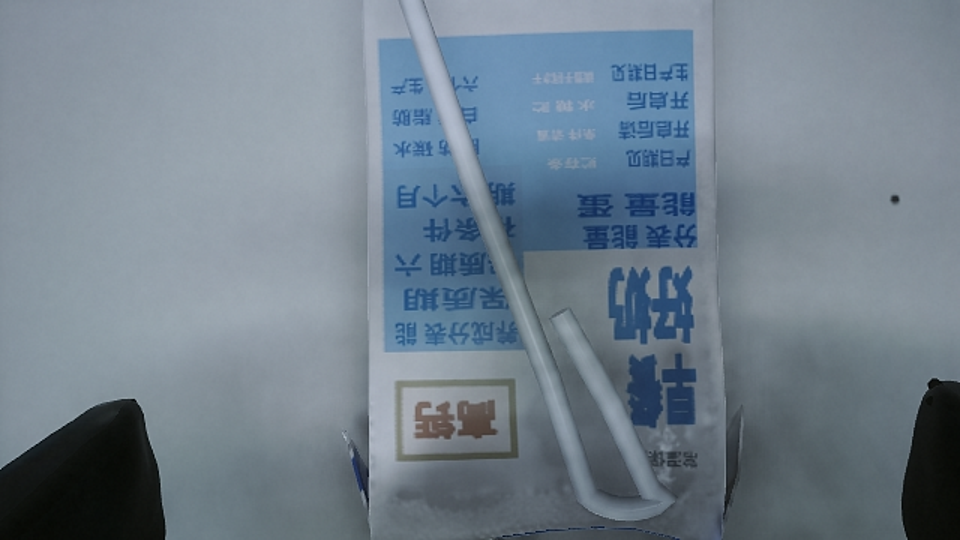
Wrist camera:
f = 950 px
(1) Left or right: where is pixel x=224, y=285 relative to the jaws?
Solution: left
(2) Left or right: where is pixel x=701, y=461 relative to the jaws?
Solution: right
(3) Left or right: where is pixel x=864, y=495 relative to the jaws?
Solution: right
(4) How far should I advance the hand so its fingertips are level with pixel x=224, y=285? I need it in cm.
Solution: 8 cm
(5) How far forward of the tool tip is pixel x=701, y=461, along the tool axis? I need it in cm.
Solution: 3 cm
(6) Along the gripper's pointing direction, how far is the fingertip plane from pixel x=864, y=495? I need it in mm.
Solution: 57 mm
